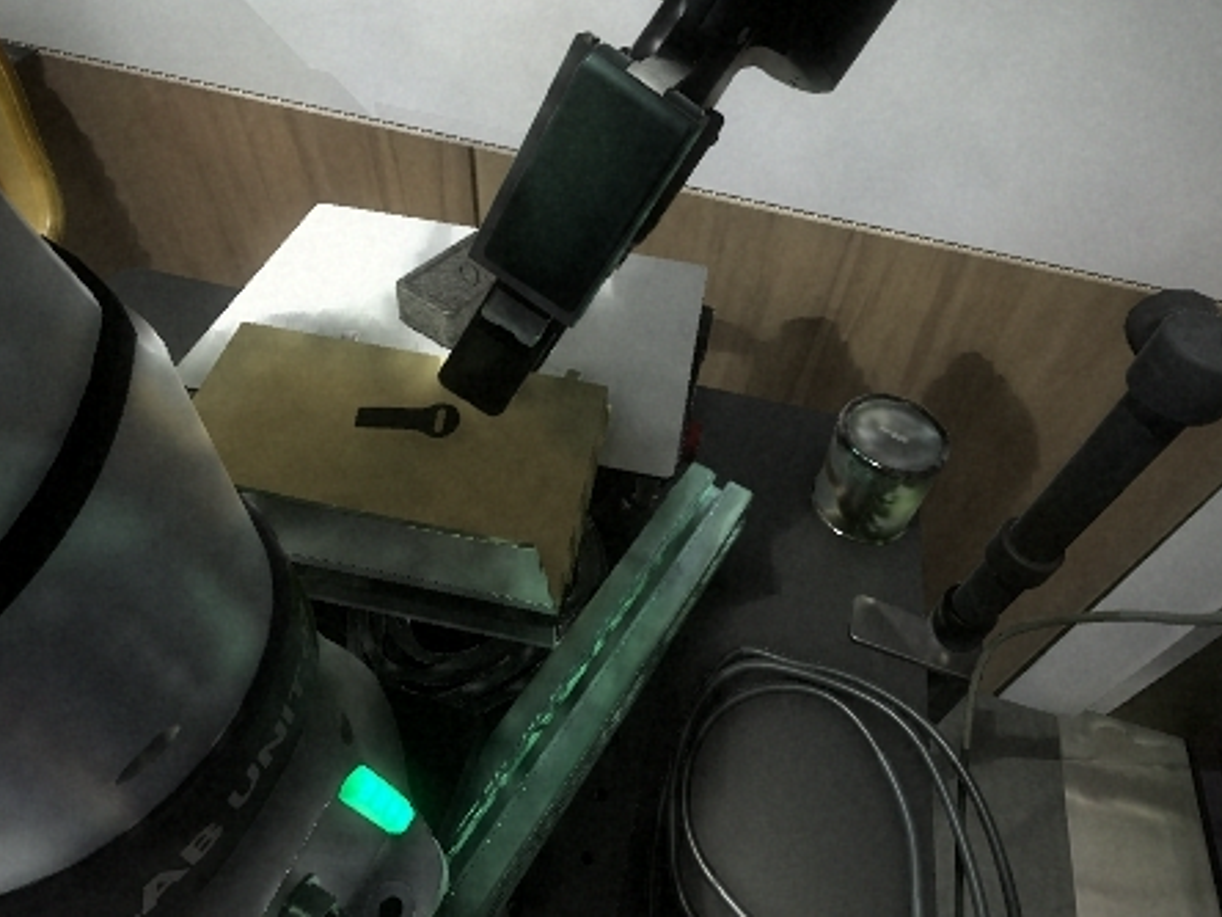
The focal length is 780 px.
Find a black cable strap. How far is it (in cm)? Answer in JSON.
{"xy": [411, 414], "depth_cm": 40.8}
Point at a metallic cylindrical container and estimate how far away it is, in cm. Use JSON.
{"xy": [857, 488], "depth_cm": 44.1}
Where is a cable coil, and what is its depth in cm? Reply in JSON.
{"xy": [838, 678], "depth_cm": 40.0}
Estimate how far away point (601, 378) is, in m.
0.48
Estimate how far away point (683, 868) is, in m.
0.35
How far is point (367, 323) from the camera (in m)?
0.50
